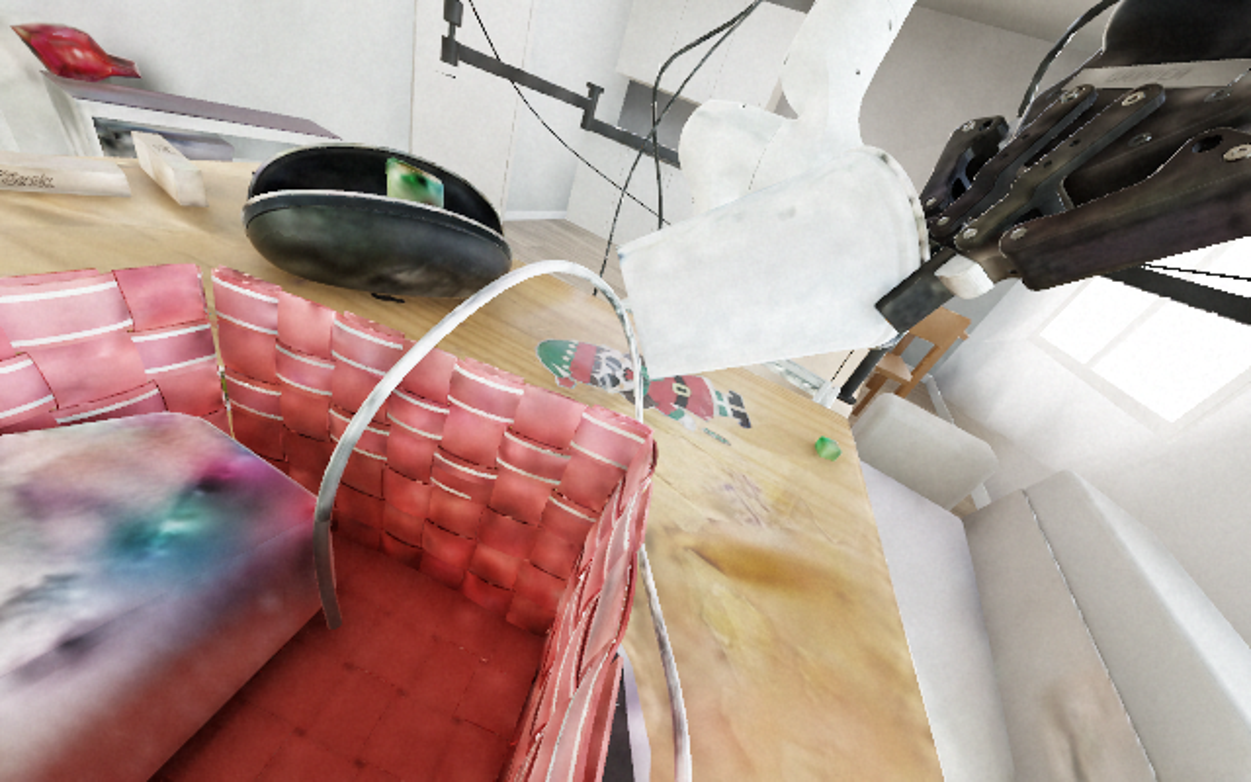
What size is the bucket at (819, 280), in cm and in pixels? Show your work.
Actual size ~ 14.1 cm
Edges: (631, 306), (928, 232)
Size in pixels = sqrt((928 - 631)**2 + (306 - 232)**2) = 306 px
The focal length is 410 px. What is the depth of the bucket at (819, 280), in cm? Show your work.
Distance from the camera = focal length * actual size / size in pixels = 410 * 14.1 / 306 = 18.9 cm
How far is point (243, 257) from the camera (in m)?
0.258
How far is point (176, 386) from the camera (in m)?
0.107
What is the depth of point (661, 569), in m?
0.176
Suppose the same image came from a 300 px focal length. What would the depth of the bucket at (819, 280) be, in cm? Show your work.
Distance from the camera = focal length * actual size / size in pixels = 300 * 14.1 / 306 = 13.8 cm
